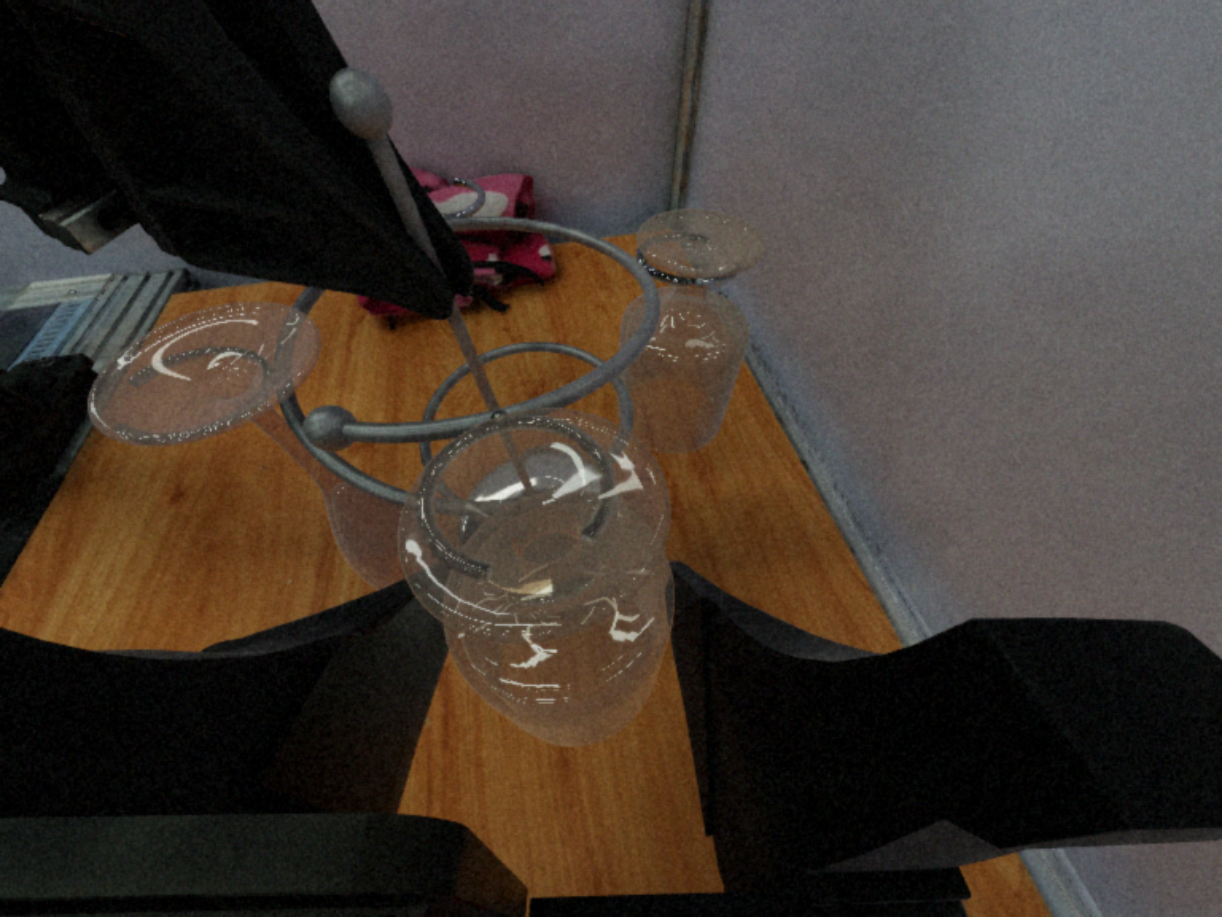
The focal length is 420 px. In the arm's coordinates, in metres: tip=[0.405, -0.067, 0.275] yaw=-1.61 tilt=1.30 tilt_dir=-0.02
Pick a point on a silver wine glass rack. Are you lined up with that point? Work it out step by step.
Silver wine glass rack: at (342, 430)
Where the gripper would land, going straight down: (595, 658)
Offset right in the image ≈ -0.056 m
Offset up in the image ≈ 0.020 m
Image right, in the arm's axes = (cos(yaw), sin(yaw)) = (cos(-1.61), sin(-1.61)) = (-0.039, -0.999)
Image up, in the arm's axes = (-sin(yaw), cos(yaw)) = (0.999, -0.039)
Move = offset right * image right + offset up * image up = -0.056 * (-0.039, -0.999) + 0.020 * (0.999, -0.039) = (0.022, 0.055) m
Target = tip + move = (0.405, -0.067) + (0.022, 0.055) = (0.427, -0.012) m
Length of the move = sqrt(0.022^2 + 0.055^2) = 0.059 m
Lined up (within 0.02 m)? 0.059 >= 0.02, so no
